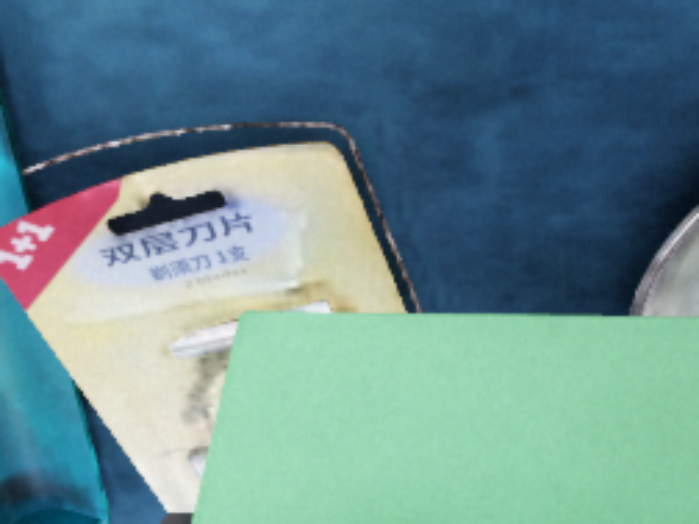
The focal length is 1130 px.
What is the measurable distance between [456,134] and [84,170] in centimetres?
9.1

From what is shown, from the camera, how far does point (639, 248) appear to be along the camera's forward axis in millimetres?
272

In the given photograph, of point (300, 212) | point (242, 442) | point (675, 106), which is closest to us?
point (242, 442)

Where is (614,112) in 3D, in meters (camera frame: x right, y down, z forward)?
(0.059, -0.034, 0.249)

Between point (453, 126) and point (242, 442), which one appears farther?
point (453, 126)

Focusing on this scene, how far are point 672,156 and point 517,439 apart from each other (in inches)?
5.06

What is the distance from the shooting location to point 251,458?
0.145 meters

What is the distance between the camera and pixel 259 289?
0.939ft

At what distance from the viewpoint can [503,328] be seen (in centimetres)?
16.3

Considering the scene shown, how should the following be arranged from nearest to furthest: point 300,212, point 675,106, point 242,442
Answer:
point 242,442 → point 675,106 → point 300,212

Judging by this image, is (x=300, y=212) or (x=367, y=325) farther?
(x=300, y=212)

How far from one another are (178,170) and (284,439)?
127 millimetres

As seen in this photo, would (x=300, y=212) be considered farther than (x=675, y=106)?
Yes

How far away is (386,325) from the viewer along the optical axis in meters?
0.165

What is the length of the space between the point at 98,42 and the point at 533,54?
0.316 ft

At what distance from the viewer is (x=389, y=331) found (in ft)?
0.539

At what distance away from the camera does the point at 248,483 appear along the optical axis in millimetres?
142

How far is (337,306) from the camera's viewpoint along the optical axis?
289mm

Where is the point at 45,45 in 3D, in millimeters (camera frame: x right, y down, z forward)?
(-67, -48, 261)

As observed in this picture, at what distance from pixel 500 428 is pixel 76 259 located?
158mm

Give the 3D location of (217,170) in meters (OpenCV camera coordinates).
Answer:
(-0.030, -0.021, 0.264)

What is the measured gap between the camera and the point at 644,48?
0.237 metres

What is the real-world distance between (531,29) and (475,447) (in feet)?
0.396
